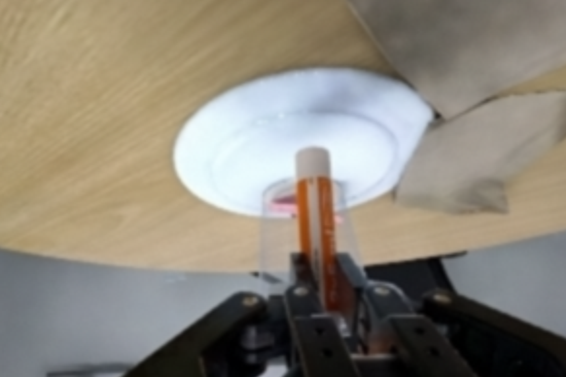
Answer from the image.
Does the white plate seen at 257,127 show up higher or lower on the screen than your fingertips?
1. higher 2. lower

1

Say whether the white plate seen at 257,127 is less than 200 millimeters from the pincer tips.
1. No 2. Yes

2

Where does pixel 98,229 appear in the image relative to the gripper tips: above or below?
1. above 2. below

1

